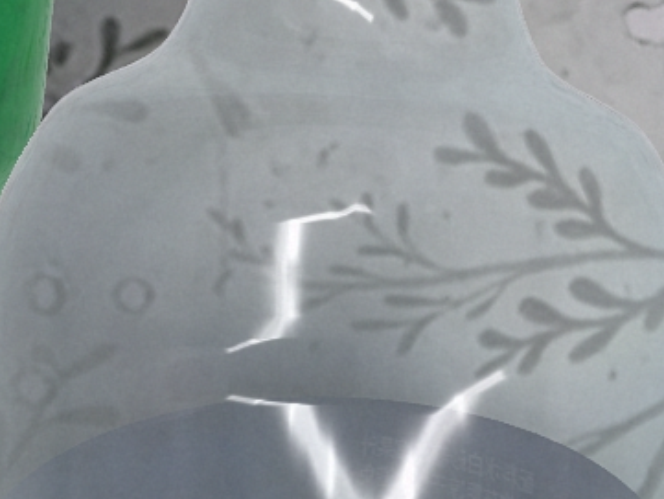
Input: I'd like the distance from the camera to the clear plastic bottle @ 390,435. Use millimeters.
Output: 46 mm
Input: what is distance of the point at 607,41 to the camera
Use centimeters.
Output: 11.5 cm
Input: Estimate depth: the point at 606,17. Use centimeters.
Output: 11.4 cm
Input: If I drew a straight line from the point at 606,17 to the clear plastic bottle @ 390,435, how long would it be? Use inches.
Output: 3.4 in
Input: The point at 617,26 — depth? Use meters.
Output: 0.115 m
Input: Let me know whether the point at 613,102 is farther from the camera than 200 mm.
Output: no
